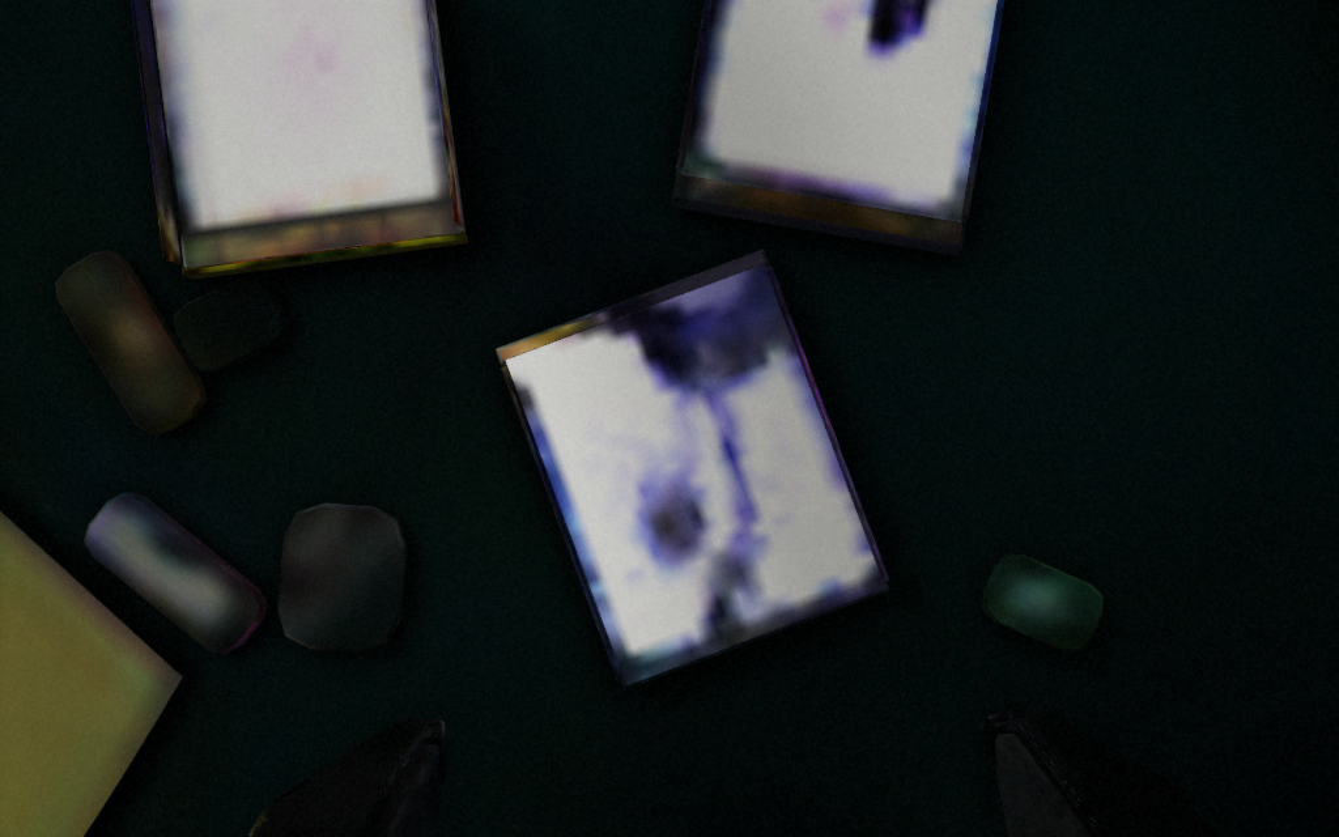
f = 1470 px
Does the flat rectangular block at (681, 386) stretch wider than 0.43 in? (Y/N)
Y

Estimate the camera's range to the flat rectangular block at (681, 386).
5.3 in

